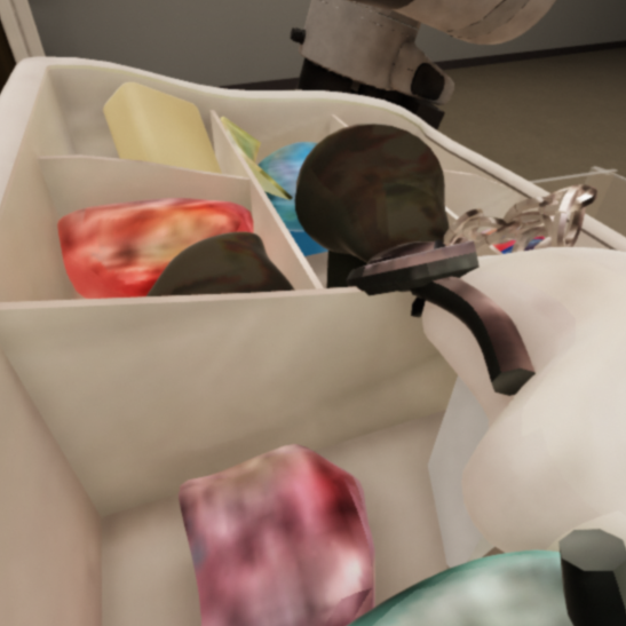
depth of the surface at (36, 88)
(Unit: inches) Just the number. 4.6
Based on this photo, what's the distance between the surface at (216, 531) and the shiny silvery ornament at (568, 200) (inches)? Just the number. 2.9
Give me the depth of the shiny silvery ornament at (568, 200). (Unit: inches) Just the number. 2.9
